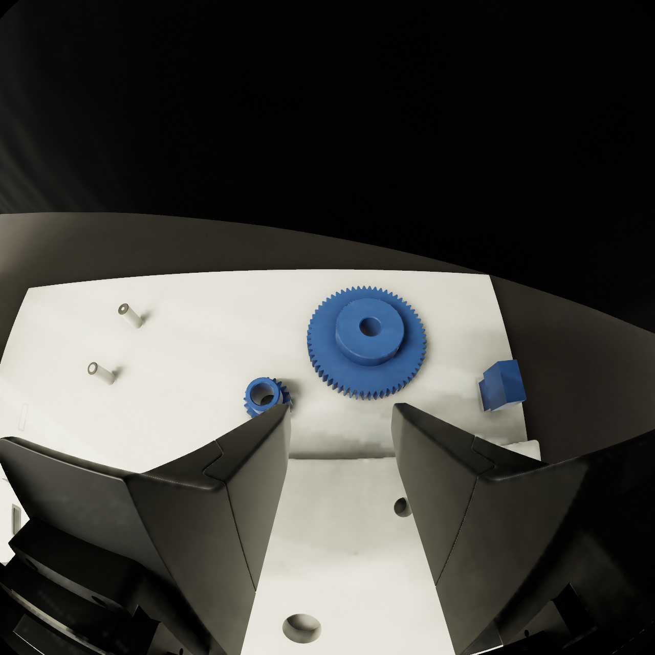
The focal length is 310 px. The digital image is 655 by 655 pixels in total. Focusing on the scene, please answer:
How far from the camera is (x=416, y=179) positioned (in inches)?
20.00

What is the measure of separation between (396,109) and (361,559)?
21.19 inches

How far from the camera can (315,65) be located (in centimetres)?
35.5

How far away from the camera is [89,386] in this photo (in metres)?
0.151

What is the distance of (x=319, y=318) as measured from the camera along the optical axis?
0.531 ft

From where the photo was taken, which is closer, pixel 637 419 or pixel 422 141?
pixel 637 419

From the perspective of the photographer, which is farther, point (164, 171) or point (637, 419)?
point (164, 171)

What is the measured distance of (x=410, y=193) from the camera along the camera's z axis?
538 mm

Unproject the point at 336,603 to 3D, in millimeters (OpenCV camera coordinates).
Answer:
(4, 116, 94)

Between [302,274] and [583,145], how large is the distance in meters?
0.521

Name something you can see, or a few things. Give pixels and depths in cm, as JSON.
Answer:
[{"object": "blue rectangular plug", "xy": [500, 386], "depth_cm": 12.9}, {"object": "small blue gear", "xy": [280, 396], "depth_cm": 13.3}]

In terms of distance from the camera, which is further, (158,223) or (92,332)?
(158,223)

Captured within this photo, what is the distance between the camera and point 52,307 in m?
0.178

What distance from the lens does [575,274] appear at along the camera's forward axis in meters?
0.555

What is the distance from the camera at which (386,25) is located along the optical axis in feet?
0.909

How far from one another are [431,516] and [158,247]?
9.50 inches

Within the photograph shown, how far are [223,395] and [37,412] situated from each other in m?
0.145

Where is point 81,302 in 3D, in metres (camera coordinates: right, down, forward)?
(-0.183, -0.019, 0.180)
